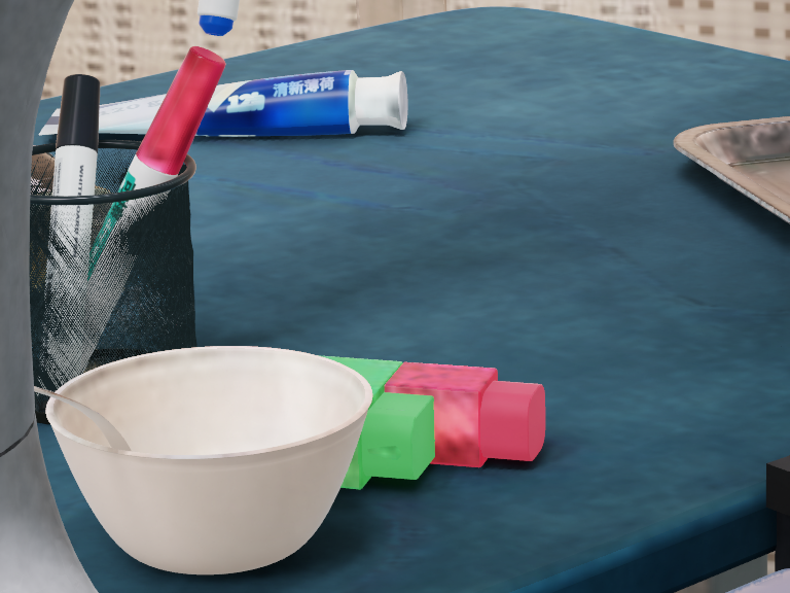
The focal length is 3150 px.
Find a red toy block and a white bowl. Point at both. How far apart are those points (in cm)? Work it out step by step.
Red toy block: pixel (499, 411), depth ~ 120.2 cm
White bowl: pixel (256, 494), depth ~ 108.6 cm
Gap across the image ~ 9.1 cm
Depth gap = 120.2 - 108.6 = 11.6 cm
Distance = sqrt(gap across the image**2 + depth gap**2) = sqrt(9.1**2 + 11.6**2) = 14.7 cm
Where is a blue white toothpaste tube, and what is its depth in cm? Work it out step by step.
Pixel: (241, 106)
Edge pixels: (275, 77), (277, 135)
Span in pixels = sqrt((277 - 275)**2 + (135 - 77)**2) = 58 px
Actual span ~ 3.1 cm
Distance from the camera = focal length * actual span / span in pixels = 3150 * 3.1 / 58 = 168.4 cm
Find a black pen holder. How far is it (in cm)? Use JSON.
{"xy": [164, 254], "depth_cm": 126.3}
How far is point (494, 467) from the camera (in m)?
1.213
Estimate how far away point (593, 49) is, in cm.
187.4
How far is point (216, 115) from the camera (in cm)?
168.4
